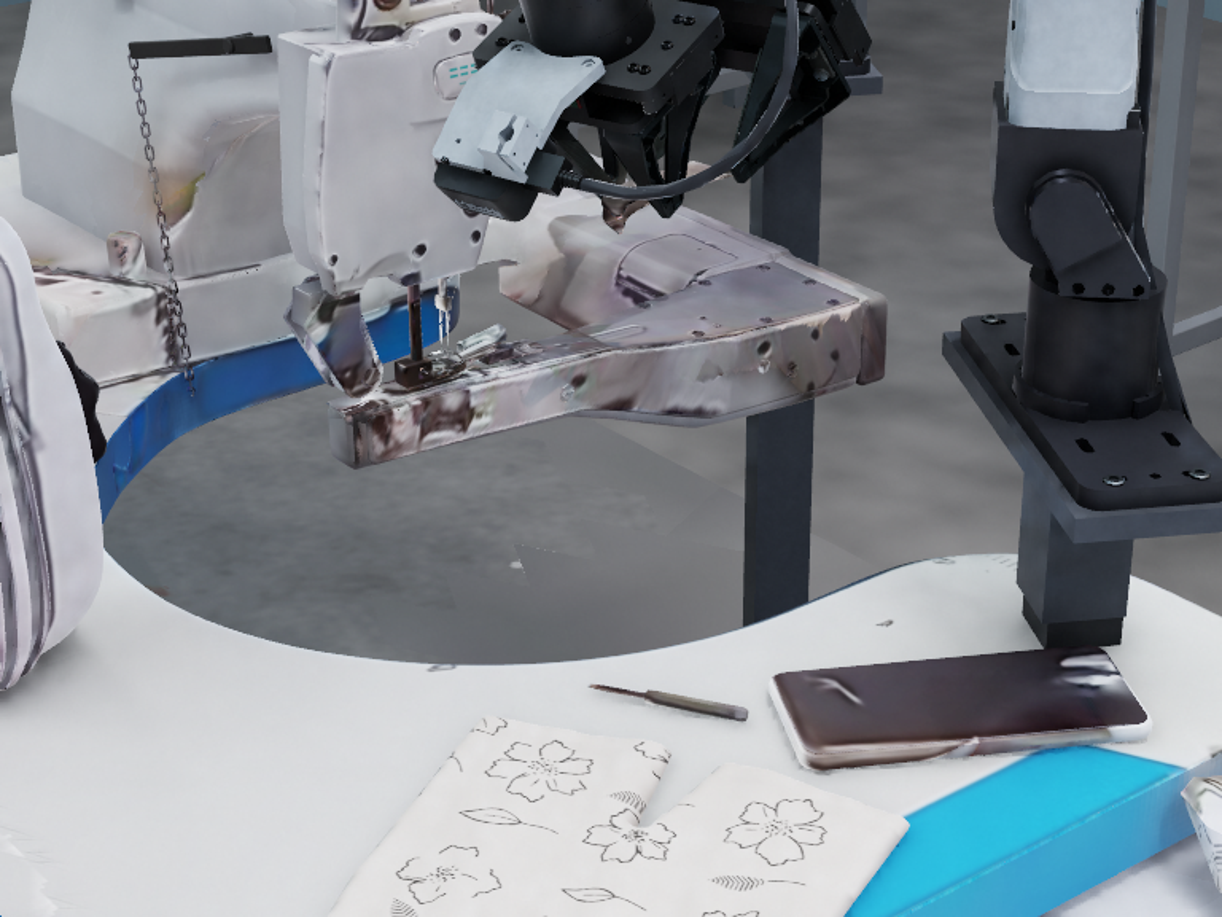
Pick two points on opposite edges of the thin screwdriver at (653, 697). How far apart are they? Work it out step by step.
Actual size ≈ 7.9 cm
Opposite edges: (587, 685), (747, 715)
Size in the image = √((747 − 587)² + (715 − 685)²) = 163 px
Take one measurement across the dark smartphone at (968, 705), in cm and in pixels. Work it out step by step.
Actual size ≈ 16.4 cm
Opposite edges: (782, 723), (1132, 691)
Size in the image = √((1132 − 782)² + (723 − 691)²) = 351 px
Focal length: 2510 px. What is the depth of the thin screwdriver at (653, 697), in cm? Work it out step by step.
Depth = focal length × actual size / size in the image = 2510 × 7.9 / 163 = 121.7 cm
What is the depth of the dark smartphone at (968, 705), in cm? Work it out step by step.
Depth = focal length × actual size / size in the image = 2510 × 16.4 / 351 = 117.3 cm
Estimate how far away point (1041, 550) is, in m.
1.193
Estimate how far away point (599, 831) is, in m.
1.058
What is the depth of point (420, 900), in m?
1.018
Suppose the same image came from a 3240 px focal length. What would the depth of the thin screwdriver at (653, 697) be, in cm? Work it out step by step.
Depth = focal length × actual size / size in the image = 3240 × 7.9 / 163 = 157.0 cm
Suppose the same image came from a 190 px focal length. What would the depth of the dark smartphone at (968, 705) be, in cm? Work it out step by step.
Depth = focal length × actual size / size in the image = 190 × 16.4 / 351 = 8.9 cm
